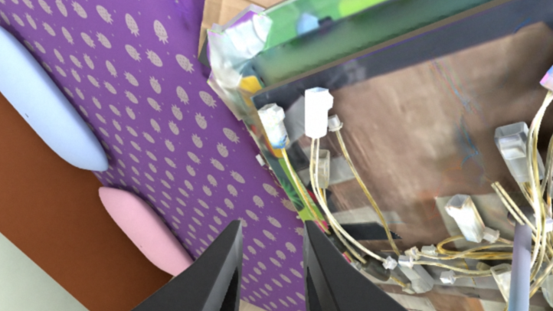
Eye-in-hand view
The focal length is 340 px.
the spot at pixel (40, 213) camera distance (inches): 56.8
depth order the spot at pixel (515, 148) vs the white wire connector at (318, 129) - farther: white wire connector at (318, 129)
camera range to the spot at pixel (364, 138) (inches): 7.6
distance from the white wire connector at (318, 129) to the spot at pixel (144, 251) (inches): 62.6
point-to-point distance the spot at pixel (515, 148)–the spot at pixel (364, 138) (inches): 2.9
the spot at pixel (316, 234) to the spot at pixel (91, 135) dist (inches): 50.9
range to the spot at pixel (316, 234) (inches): 3.9
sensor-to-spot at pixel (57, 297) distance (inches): 62.4
